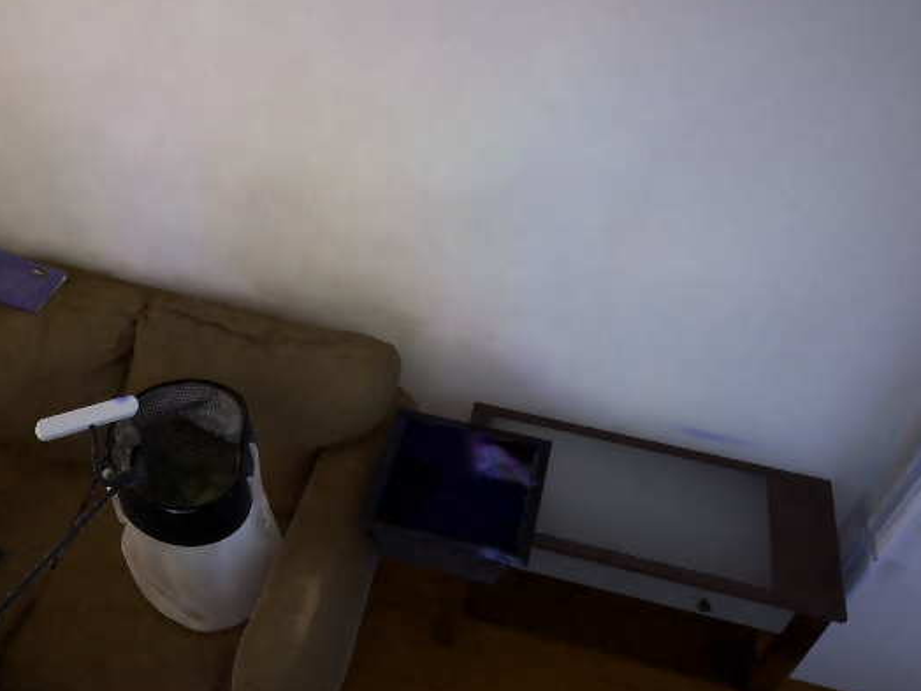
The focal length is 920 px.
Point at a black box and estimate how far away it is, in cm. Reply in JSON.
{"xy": [456, 558], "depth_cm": 203.9}
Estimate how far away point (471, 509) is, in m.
2.025
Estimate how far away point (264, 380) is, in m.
2.233
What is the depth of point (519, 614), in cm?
255.1
